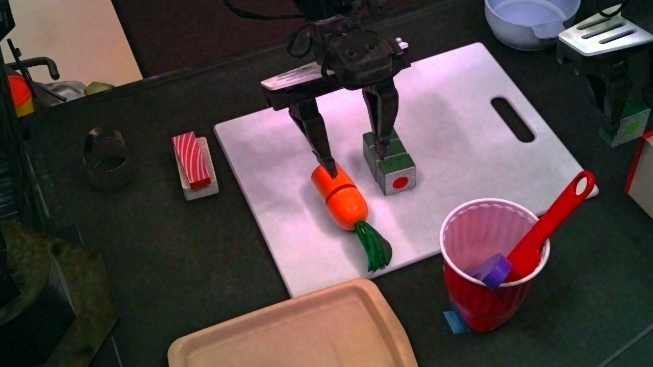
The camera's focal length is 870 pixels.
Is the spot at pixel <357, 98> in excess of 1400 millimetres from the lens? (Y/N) N
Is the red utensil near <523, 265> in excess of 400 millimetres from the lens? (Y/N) Y
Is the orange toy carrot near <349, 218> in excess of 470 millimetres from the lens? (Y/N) Y
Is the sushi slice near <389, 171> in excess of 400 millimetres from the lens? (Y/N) Y
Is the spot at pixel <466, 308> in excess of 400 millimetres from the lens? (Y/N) Y
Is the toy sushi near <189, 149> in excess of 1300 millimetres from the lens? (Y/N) N
